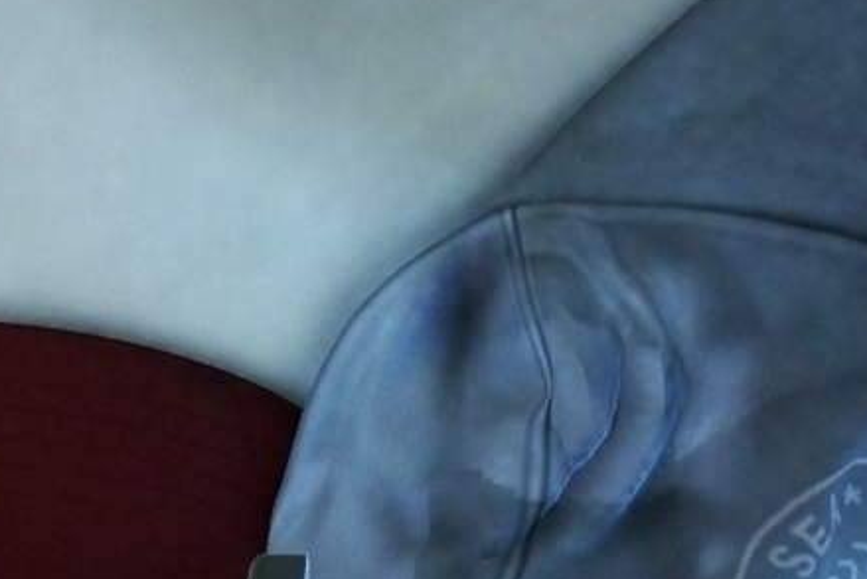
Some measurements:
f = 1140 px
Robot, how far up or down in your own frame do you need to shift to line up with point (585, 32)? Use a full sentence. Viewed through the wrist-mounted camera, point (585, 32) is displaced vertically from the gripper's boresight by 78 mm up.
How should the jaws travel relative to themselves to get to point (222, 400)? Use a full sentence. Relative to the gripper's fingertips, point (222, 400) is positioned 69 mm left, 1 mm up and 83 mm forward.
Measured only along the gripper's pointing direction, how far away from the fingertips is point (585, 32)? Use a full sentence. Depth-wise, along the approach, point (585, 32) lies in front of the fingers by 73 mm.
